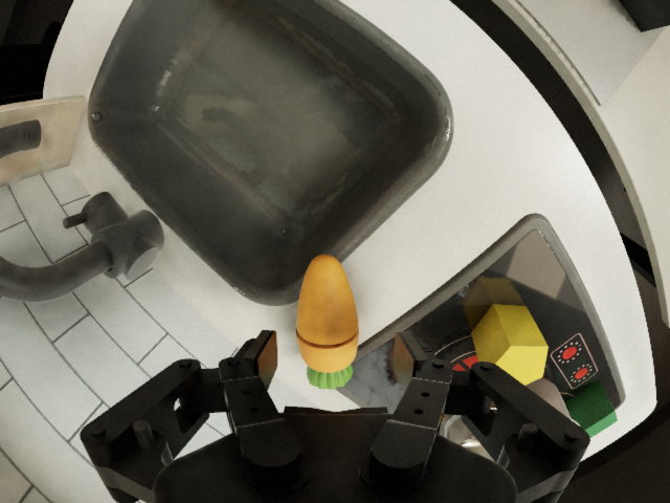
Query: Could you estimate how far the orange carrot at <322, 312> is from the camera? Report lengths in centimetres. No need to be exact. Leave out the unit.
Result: 15
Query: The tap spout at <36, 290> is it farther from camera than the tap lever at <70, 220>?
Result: no
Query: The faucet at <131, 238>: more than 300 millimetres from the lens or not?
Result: no
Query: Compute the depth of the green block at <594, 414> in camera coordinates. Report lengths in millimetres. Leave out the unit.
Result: 148
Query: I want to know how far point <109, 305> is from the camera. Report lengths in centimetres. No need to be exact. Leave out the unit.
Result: 16
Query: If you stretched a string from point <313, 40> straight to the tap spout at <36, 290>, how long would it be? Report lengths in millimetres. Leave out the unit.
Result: 237
